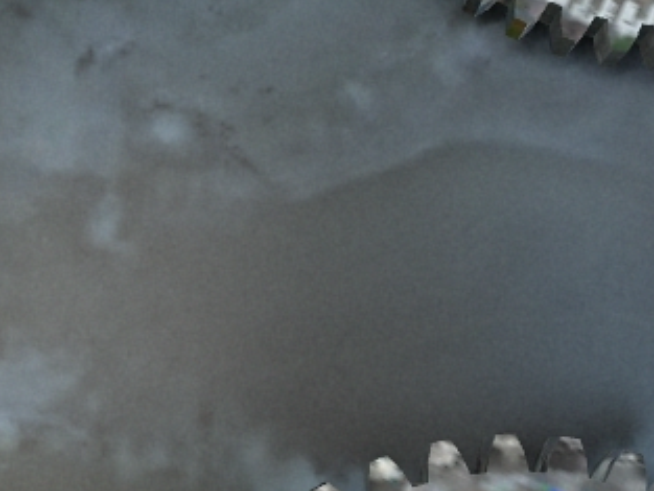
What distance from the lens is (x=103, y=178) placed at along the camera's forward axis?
0.19 meters

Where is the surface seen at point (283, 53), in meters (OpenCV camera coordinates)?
(-0.007, -0.031, 0.194)

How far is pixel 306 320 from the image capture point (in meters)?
0.19

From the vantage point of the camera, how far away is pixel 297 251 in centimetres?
18.8

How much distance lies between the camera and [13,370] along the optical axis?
0.18 meters

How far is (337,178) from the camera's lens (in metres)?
0.19

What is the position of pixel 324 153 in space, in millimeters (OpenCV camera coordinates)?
(0, -15, 191)

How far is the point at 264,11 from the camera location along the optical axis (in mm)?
195

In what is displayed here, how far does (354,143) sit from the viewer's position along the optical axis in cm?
19.1

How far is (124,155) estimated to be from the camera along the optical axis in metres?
0.19

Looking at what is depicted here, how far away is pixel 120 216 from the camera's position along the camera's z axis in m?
0.19
